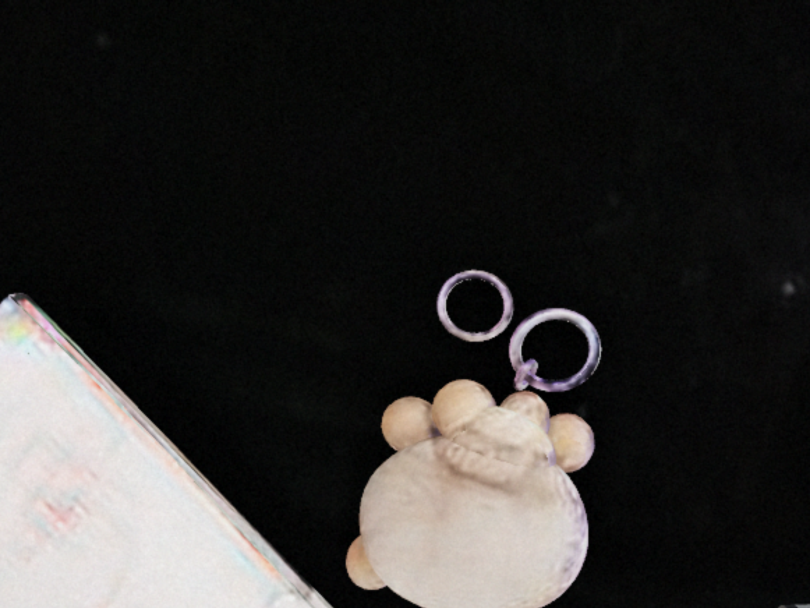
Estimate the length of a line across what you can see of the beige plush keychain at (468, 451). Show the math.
Real span ≈ 5.8 cm
Edge pixels: (382, 430), (568, 477)
Span in pixels = √((568 - 382)² + (477 - 430)²) = 192 px
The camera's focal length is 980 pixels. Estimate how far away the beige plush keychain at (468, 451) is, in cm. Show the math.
Distance from the camera = focal length × real span / span in pixels = 980 × 5.8 / 192 = 29.6 cm
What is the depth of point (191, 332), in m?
0.309
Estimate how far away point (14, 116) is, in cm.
29.6
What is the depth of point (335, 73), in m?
0.296
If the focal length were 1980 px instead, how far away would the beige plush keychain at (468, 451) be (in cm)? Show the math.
Distance from the camera = focal length × real span / span in pixels = 1980 × 5.8 / 192 = 59.8 cm
